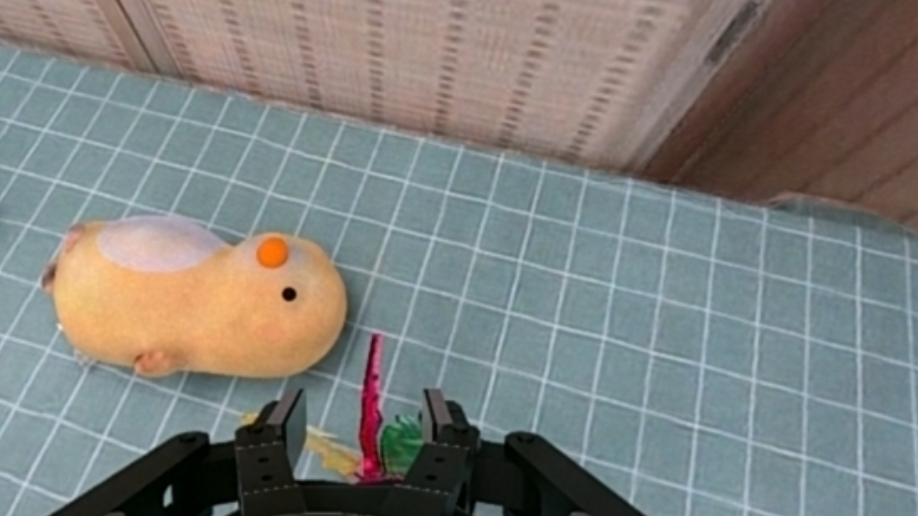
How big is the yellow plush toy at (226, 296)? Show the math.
True size ≈ 19.2 cm
Opposite edges: (53, 296), (344, 296)
Apparent size = 344 - 53 = 291 px
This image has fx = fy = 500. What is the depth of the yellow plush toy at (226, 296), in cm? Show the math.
Distance = focal length · true size / apparent size = 500 · 19.2 / 291 = 33.0 cm
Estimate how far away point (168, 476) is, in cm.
13.0
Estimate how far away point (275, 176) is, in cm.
46.0
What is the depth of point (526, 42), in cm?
38.0
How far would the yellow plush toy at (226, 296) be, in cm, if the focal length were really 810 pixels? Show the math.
Distance = focal length · true size / apparent size = 810 · 19.2 / 291 = 53.4 cm
